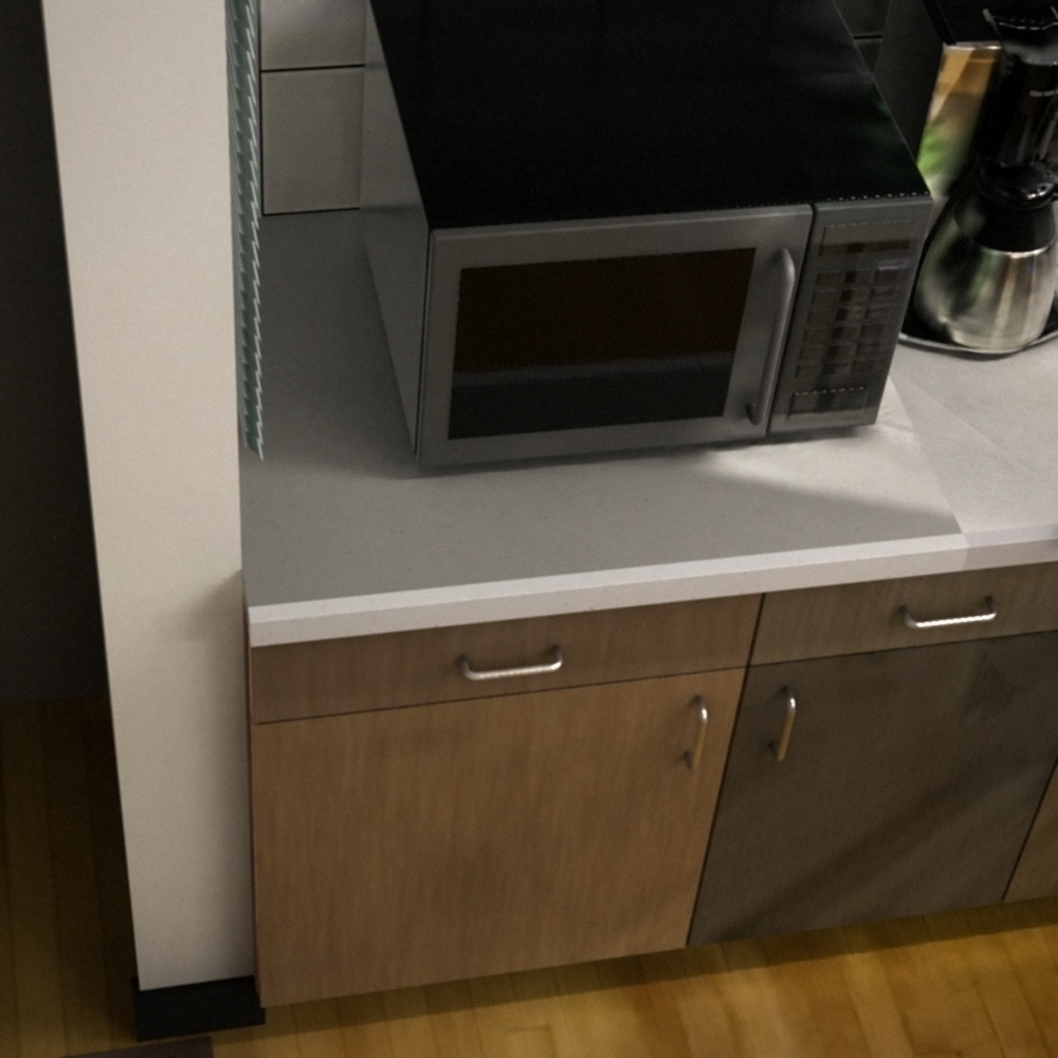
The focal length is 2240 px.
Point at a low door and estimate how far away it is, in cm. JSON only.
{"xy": [478, 841], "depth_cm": 258.8}
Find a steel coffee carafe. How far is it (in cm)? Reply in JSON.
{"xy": [1013, 264], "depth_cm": 245.5}
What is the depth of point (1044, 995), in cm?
295.9
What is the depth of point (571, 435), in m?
2.335
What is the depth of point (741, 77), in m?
2.324
